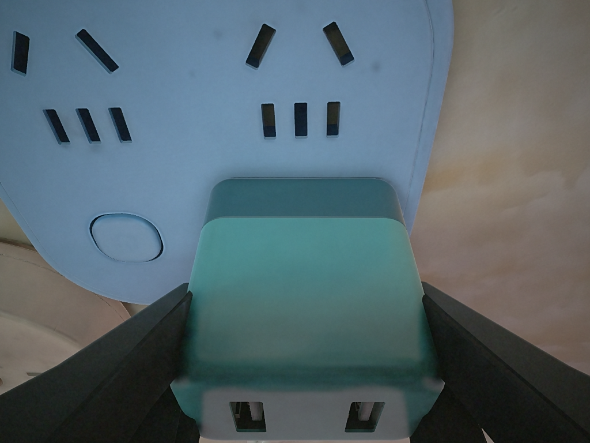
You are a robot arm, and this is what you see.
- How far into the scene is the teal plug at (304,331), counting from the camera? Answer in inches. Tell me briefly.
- The teal plug at (304,331) sits about 2.4 inches away.
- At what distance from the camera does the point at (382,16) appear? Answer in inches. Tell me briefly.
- Depth: 2.6 inches.
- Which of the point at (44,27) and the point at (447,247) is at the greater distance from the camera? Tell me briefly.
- The point at (447,247), I'd say.
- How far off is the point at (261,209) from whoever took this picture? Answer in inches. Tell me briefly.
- 3.1 inches.
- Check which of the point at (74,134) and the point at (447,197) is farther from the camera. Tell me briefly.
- The farther one is the point at (447,197).
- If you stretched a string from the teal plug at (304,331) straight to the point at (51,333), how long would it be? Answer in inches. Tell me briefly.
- roughly 4.3 inches
